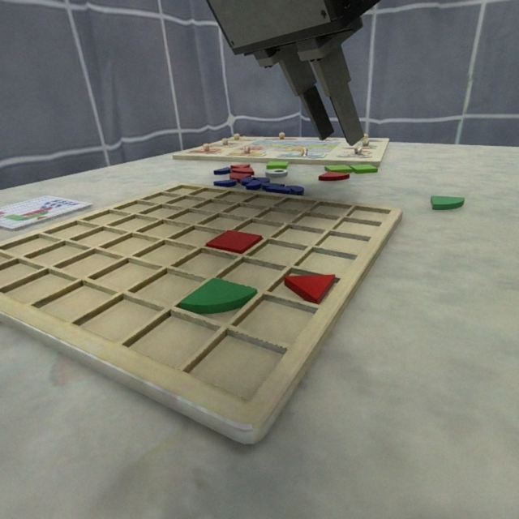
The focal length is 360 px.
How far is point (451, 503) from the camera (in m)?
0.085
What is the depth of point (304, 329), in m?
0.136
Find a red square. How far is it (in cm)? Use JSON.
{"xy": [249, 240], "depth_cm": 21.4}
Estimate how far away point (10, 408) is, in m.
0.115
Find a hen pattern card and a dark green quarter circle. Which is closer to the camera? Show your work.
Hen pattern card: pixel (36, 212), depth ≈ 30.2 cm
Dark green quarter circle: pixel (236, 295), depth ≈ 15.7 cm
Depths: 15.7 < 30.2
Closer to the camera: dark green quarter circle
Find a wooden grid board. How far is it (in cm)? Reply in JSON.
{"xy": [88, 288], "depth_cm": 17.8}
